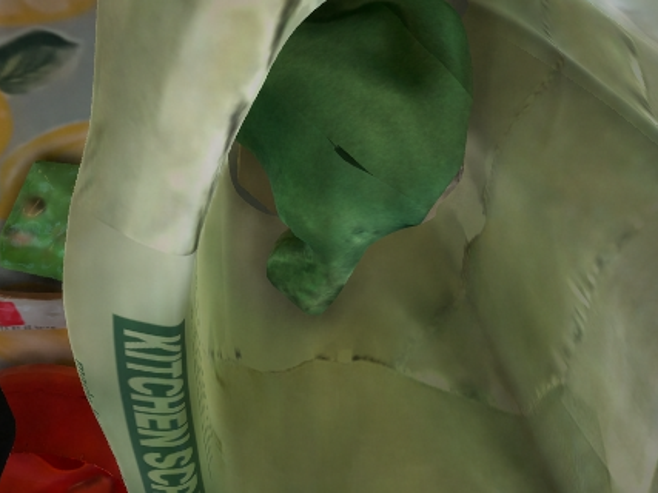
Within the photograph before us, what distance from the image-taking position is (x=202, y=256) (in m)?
0.275

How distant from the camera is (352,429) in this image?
13.32 inches

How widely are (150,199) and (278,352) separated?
0.654 ft

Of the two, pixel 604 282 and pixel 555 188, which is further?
pixel 555 188

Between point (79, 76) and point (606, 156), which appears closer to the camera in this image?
point (606, 156)

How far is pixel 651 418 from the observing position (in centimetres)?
23.1

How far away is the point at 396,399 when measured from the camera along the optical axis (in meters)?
0.341

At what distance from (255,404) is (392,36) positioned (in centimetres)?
16.6

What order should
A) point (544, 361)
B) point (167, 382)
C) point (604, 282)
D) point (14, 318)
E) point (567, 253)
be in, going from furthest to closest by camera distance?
point (14, 318)
point (544, 361)
point (567, 253)
point (604, 282)
point (167, 382)

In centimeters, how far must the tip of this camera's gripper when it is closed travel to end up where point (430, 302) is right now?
29.1

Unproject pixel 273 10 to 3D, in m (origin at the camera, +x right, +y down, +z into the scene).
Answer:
(-0.011, -0.046, 0.150)

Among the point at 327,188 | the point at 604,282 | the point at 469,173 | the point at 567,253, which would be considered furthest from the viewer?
the point at 469,173

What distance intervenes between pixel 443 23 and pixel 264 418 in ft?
0.607

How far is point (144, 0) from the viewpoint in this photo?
0.507ft

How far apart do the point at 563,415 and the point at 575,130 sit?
4.21 inches

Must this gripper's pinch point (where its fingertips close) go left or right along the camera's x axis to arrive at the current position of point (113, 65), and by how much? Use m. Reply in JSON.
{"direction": "left", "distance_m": 0.051}

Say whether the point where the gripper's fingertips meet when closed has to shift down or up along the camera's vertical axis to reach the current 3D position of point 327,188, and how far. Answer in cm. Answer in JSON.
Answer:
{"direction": "up", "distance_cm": 3.0}

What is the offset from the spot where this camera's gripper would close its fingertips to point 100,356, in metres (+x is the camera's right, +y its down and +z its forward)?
(-0.066, 0.024, 0.114)

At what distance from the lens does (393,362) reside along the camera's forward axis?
1.162 ft

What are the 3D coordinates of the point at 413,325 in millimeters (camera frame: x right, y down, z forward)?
(41, 38, 369)

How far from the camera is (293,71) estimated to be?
31.0 cm

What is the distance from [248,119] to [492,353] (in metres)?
0.152

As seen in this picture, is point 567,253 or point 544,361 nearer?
point 567,253

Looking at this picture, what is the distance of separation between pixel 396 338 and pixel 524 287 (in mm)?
76

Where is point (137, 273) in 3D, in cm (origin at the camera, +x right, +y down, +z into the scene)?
(-4.6, 0.7, 18.8)

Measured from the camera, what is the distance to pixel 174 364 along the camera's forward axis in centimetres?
20.7

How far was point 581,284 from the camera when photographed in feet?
0.861
